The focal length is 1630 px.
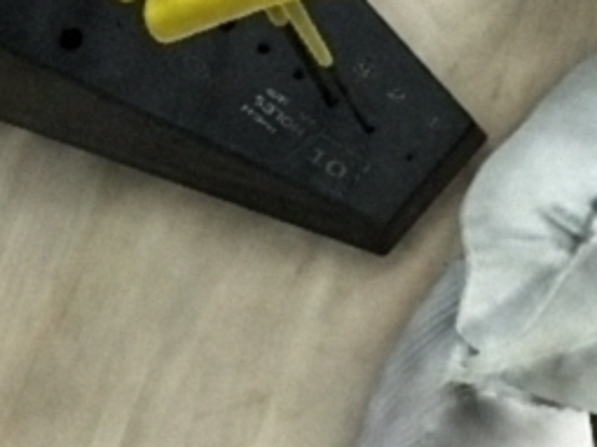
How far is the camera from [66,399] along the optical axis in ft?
1.758

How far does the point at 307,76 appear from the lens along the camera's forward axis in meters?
0.547

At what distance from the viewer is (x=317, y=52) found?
0.493 meters

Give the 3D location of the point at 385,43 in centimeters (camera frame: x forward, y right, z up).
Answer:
(54.9, 2.9, 6.1)

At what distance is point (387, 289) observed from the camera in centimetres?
53.0

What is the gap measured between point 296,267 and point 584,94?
0.363 feet

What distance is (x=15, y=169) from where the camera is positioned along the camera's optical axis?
58.3cm

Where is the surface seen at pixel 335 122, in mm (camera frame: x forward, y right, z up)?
(540, 12, 33)

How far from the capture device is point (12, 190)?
579 millimetres

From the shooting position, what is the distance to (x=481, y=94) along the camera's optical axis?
55.8cm

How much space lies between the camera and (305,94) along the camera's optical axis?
0.544 m

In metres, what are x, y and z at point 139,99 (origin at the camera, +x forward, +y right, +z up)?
(0.548, -0.053, 0.042)

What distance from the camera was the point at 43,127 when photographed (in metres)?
0.583
